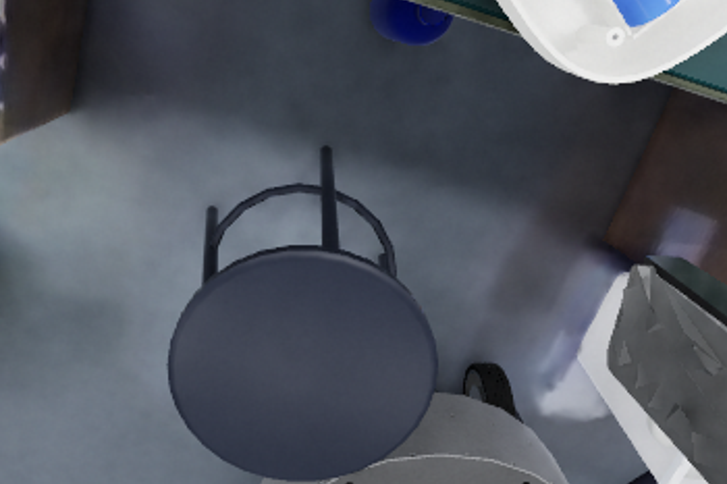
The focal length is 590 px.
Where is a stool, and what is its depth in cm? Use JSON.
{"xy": [260, 347], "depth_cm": 63.2}
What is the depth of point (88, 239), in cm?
105.3
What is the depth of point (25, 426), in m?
1.186
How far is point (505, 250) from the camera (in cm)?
106.5
